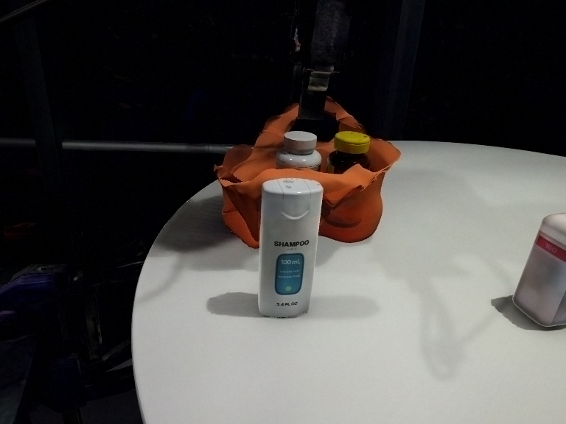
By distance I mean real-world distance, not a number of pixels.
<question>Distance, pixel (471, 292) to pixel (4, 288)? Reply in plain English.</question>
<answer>Looks like 43.9cm.</answer>
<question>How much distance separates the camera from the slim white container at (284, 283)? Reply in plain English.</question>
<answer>Somewhere near 35.8cm.</answer>
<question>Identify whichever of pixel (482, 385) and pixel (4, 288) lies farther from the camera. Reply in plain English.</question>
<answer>Pixel (4, 288), I'd say.</answer>
